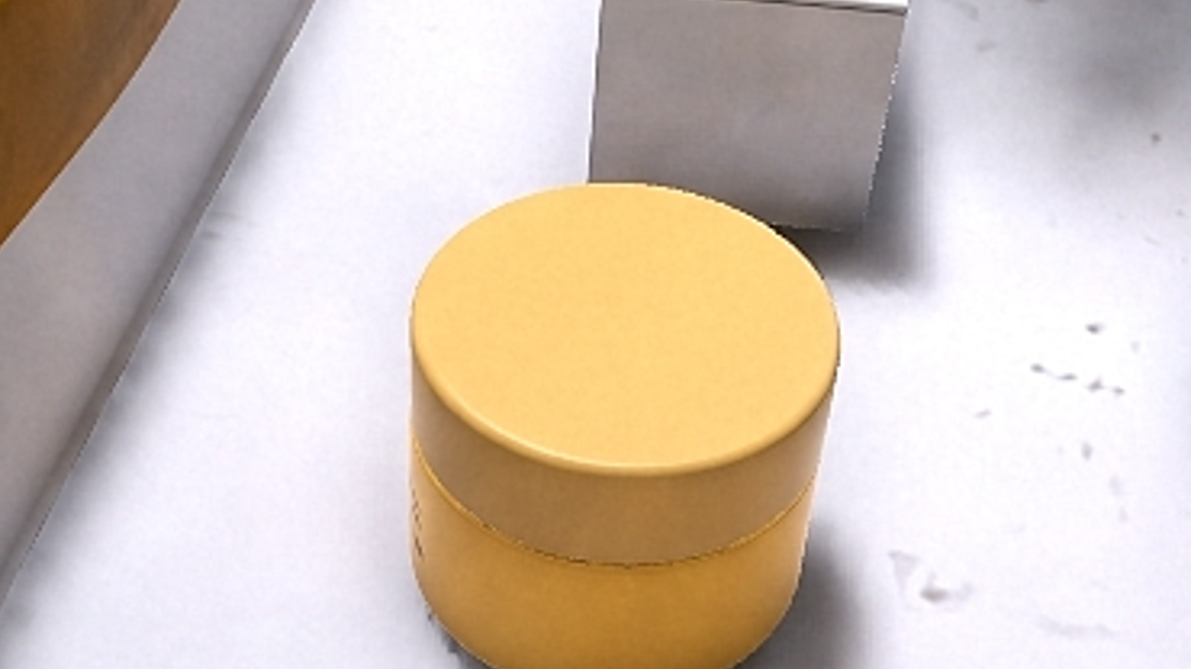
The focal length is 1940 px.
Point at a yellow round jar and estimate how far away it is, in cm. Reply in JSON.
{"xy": [680, 612], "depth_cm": 17.9}
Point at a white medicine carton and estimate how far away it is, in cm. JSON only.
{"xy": [690, 88], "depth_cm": 22.6}
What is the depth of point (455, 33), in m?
0.262
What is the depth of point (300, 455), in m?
0.206
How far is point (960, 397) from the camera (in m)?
0.223
